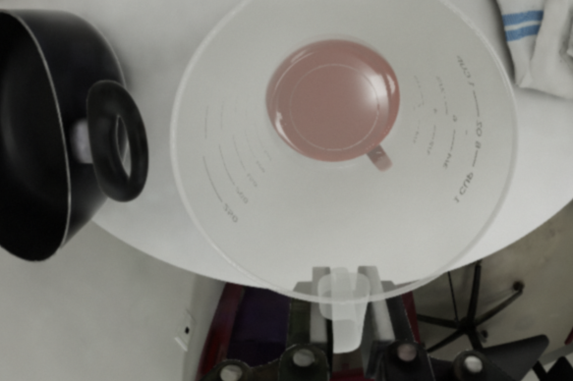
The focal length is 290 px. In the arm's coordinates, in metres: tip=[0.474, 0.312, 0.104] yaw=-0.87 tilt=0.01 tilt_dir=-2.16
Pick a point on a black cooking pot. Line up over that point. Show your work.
Black cooking pot: pixel (10, 155)
Spot straight below the gripper: (329, 155)
Error right in the image: about -0.407 m
Error up in the image: about 0.051 m
Image right, in the arm's axes = (cos(yaw), sin(yaw)) = (cos(-0.87), sin(-0.87)) = (0.645, -0.764)
Image up, in the arm's axes = (-sin(yaw), cos(yaw)) = (0.764, 0.645)
Move = error right * image right + error up * image up = -0.407 * (0.645, -0.764) + 0.051 * (0.764, 0.645) = (-0.224, 0.344) m
Target = tip + move = (0.474, 0.312) + (-0.224, 0.344) = (0.250, 0.656) m
Length of the move = sqrt((-0.224)^2 + 0.344^2) = 0.411 m
Lined up to begin with (within 0.02 m)? 0.411 >= 0.02, so no
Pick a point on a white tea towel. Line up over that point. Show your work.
White tea towel: pixel (544, 31)
Spot straight below the gripper: (329, 155)
Error right in the image: about 0.198 m
Error up in the image: about 0.145 m
Image right, in the arm's axes = (cos(yaw), sin(yaw)) = (cos(-0.87), sin(-0.87)) = (0.645, -0.764)
Image up, in the arm's axes = (-sin(yaw), cos(yaw)) = (0.764, 0.645)
Move = error right * image right + error up * image up = 0.198 * (0.645, -0.764) + 0.145 * (0.764, 0.645) = (0.238, -0.058) m
Target = tip + move = (0.474, 0.312) + (0.238, -0.058) = (0.712, 0.254) m
Length of the move = sqrt(0.238^2 + (-0.058)^2) = 0.245 m
Lined up to begin with (within 0.02 m)? 0.245 >= 0.02, so no
